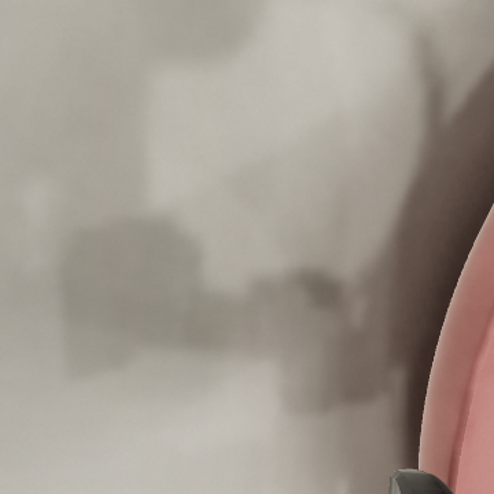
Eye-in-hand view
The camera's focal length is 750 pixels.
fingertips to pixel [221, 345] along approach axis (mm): 27
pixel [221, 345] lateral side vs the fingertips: left
